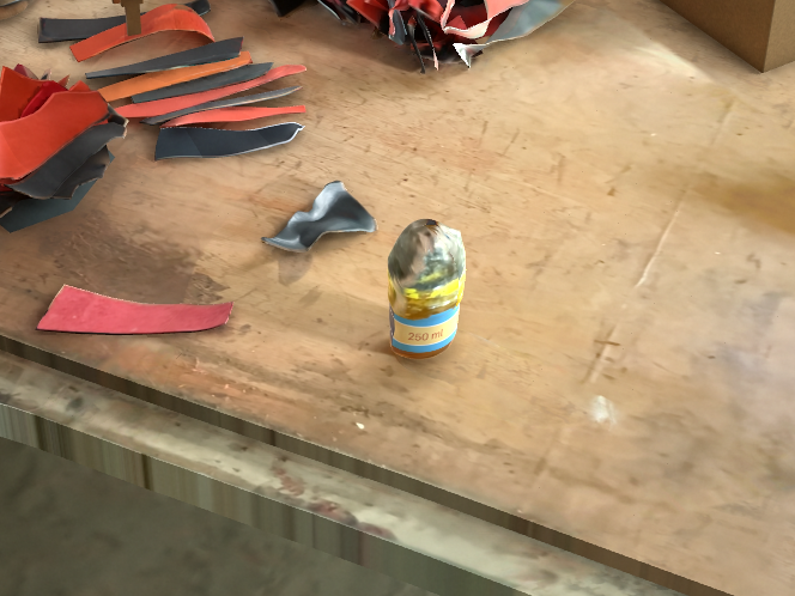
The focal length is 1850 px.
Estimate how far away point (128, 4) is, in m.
1.770
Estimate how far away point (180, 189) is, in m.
1.658
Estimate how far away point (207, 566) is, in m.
2.293
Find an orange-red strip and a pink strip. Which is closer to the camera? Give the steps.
Orange-red strip: at (168, 22), depth ≈ 182.9 cm
Pink strip: at (109, 315), depth ≈ 151.8 cm
Compare the depths: 151.8 < 182.9
Answer: pink strip
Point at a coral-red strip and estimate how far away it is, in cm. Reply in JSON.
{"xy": [274, 74], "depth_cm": 178.4}
